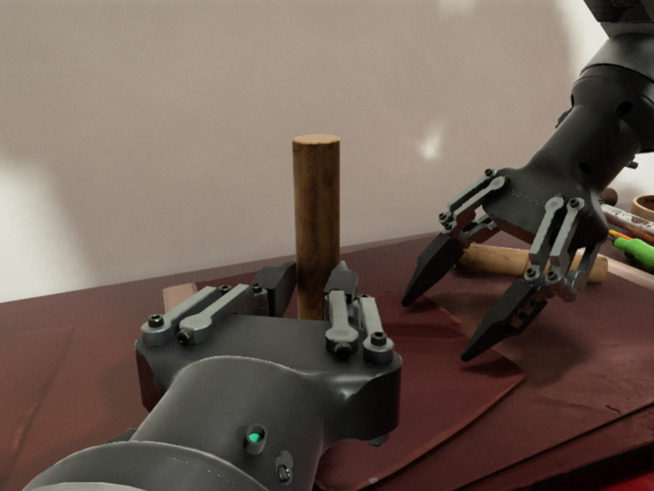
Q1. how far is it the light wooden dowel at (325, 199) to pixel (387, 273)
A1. 20.8 cm

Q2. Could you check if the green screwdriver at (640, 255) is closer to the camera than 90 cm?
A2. yes

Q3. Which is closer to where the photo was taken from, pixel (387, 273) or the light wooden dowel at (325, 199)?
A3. the light wooden dowel at (325, 199)

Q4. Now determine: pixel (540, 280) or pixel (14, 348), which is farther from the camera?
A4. pixel (14, 348)

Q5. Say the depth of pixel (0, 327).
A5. 38.0 cm

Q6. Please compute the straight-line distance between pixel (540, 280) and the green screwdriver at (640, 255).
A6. 22.9 cm

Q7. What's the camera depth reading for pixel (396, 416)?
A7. 16.9 cm

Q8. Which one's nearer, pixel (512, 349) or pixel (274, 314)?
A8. pixel (274, 314)

